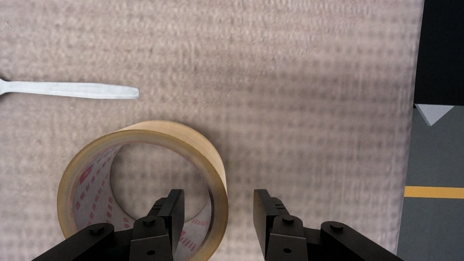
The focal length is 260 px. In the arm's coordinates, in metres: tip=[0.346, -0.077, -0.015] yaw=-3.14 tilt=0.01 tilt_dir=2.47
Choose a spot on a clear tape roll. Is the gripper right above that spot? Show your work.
Clear tape roll: at (96, 198)
Spot straight below the gripper: (218, 180)
Error right in the image: about -0.080 m
Error up in the image: about -0.003 m
Image right, in the arm's axes = (cos(yaw), sin(yaw)) = (cos(-3.14), sin(-3.14)) = (-1.000, -0.002)
Image up, in the arm's axes = (-sin(yaw), cos(yaw)) = (0.002, -1.000)
Move = error right * image right + error up * image up = -0.080 * (-1.000, -0.002) + (-0.003) * (0.002, -1.000) = (0.080, 0.003) m
New position = tip + move = (0.346, -0.077) + (0.080, 0.003) = (0.426, -0.074) m
Length of the move = sqrt(0.080^2 + 0.003^2) = 0.080 m
Lined up (within 0.02 m)? 0.080 >= 0.02, so no
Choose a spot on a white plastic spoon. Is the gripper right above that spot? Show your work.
White plastic spoon: at (79, 87)
Spot straight below the gripper: (218, 180)
Error right in the image: about -0.096 m
Error up in the image: about 0.068 m
Image right, in the arm's axes = (cos(yaw), sin(yaw)) = (cos(-3.14), sin(-3.14)) = (-1.000, -0.002)
Image up, in the arm's axes = (-sin(yaw), cos(yaw)) = (0.002, -1.000)
Move = error right * image right + error up * image up = -0.096 * (-1.000, -0.002) + 0.068 * (0.002, -1.000) = (0.096, -0.068) m
New position = tip + move = (0.346, -0.077) + (0.096, -0.068) = (0.442, -0.145) m
Length of the move = sqrt(0.096^2 + (-0.068)^2) = 0.118 m
Lined up (within 0.02 m)? 0.118 >= 0.02, so no
